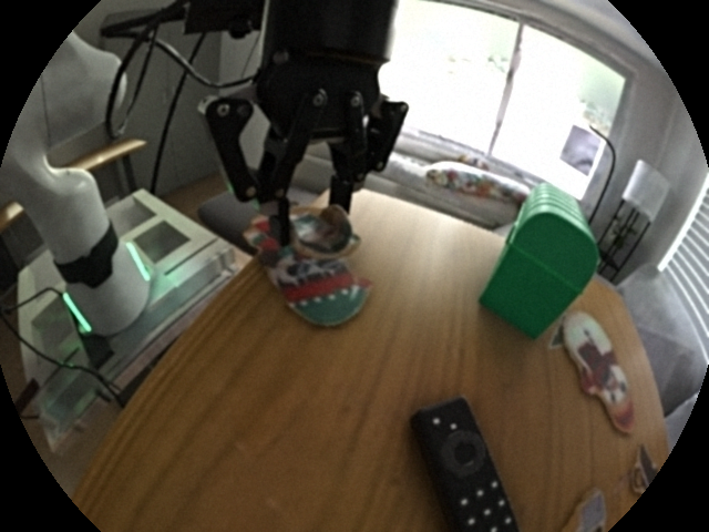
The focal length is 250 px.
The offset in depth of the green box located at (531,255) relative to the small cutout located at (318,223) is -4.7 centimetres.
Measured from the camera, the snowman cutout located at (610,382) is 13.3 centimetres away.
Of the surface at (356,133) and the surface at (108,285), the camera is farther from the surface at (108,285).
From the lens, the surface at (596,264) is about 11.5 centimetres away.
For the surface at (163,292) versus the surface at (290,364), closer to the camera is the surface at (290,364).
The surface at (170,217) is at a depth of 52.9 centimetres.
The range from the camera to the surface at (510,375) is 14.5 centimetres.
